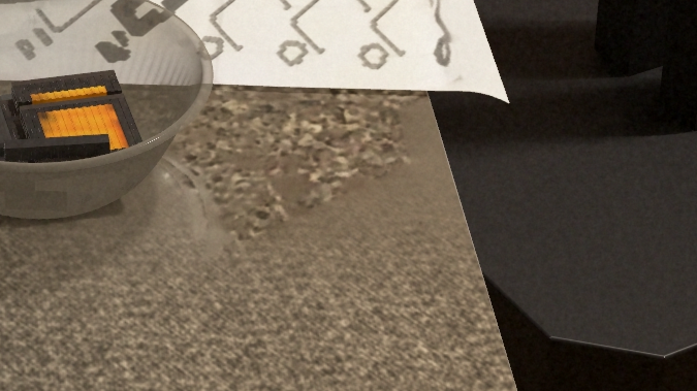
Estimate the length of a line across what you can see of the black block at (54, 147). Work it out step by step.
Physical span ≈ 5.1 cm
Opposite edges: (4, 150), (110, 144)
Span in the image = √((110 - 4)² + (150 - 144)²) = 106 px
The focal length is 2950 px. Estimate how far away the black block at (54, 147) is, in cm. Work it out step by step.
Depth = focal length · physical span / span in the image = 2950 · 5.1 / 106 = 141.9 cm
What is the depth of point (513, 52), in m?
2.532
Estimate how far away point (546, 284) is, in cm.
226.0
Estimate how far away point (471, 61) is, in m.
1.574
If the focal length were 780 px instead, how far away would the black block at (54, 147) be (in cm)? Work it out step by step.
Depth = focal length · physical span / span in the image = 780 · 5.1 / 106 = 37.5 cm
